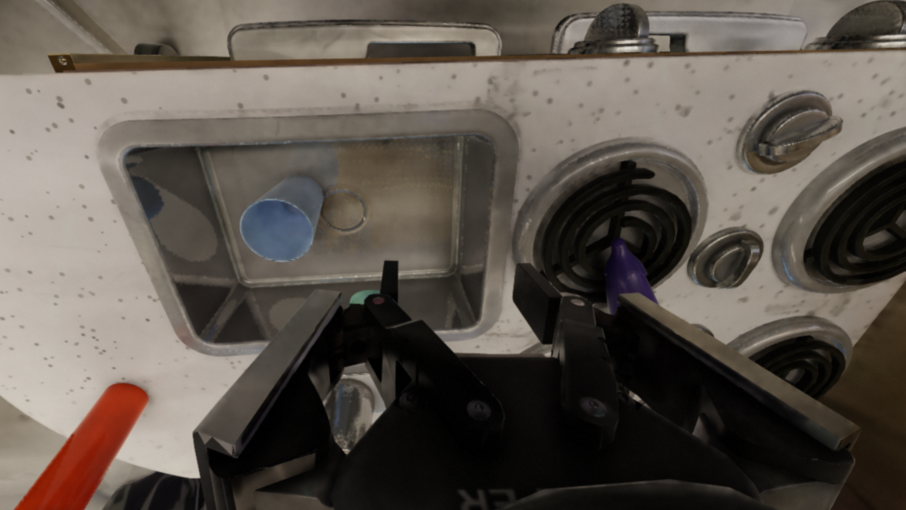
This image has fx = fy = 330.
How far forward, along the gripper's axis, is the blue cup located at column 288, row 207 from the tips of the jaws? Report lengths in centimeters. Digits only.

12.3

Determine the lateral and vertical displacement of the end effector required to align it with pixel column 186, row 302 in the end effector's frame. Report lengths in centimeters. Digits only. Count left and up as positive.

18.9, -5.5

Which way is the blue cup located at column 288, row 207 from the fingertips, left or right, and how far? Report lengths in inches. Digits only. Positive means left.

5.0

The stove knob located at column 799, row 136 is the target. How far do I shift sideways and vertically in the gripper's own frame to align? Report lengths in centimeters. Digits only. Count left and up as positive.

-21.2, 6.6

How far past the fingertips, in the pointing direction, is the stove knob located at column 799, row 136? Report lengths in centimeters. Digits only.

3.9

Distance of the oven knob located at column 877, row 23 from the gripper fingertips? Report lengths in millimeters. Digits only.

352

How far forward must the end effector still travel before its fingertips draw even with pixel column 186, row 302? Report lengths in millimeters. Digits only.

66

